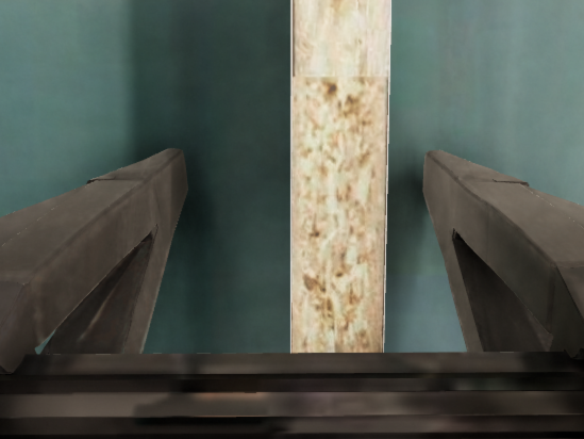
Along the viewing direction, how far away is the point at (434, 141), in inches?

Close to 6.7 in.

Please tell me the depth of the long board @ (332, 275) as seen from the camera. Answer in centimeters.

12.1 cm.

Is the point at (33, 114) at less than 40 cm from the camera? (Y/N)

Y.

